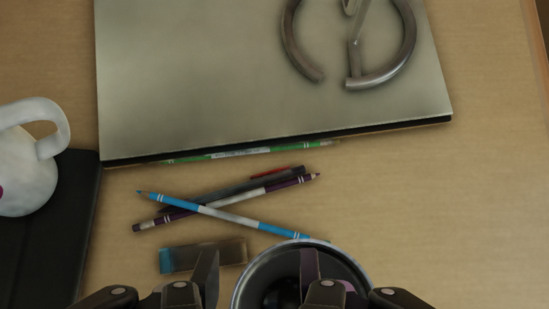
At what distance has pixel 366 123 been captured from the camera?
0.454 metres

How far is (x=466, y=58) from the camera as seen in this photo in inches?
19.60

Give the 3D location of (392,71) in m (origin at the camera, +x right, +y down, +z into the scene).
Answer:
(0.117, -0.082, 0.458)

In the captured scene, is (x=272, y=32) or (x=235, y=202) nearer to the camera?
(x=235, y=202)

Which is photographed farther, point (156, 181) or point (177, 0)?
point (177, 0)

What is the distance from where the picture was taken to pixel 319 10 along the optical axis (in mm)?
490

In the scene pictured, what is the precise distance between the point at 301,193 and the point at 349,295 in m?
0.298

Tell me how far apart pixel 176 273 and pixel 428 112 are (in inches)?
11.33

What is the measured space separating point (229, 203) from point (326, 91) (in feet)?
0.480

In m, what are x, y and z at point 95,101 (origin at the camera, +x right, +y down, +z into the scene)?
(-0.185, -0.054, 0.480)

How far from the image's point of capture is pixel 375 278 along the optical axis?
1.413 ft

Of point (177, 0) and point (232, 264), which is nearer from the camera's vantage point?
point (232, 264)

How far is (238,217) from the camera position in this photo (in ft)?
1.422

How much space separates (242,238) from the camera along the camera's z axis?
433 mm

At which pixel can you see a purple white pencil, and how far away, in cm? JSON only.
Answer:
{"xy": [277, 186], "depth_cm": 44.8}

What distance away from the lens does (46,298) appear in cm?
41.1

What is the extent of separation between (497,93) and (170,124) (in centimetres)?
33.9

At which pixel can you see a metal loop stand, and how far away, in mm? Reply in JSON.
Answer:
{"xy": [360, 81], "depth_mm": 454}

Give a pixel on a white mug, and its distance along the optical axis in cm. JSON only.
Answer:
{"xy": [21, 193], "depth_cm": 38.2}

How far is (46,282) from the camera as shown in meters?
0.415
